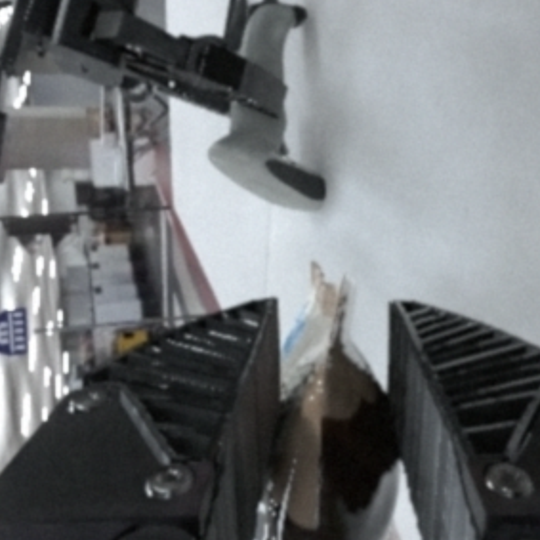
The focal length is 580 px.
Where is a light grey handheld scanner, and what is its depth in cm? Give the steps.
Location: (258, 161)
Opposite edges: (229, 132), (324, 177)
Apparent size = sqrt((324 - 229)^2 + (177 - 132)^2) = 105 px
Physical size ≈ 8.4 cm
Depth = focal length * physical size / apparent size = 580 * 8.4 / 105 = 46.4 cm
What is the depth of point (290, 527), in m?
0.09
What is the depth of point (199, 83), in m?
0.43
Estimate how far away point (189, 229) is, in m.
1.46
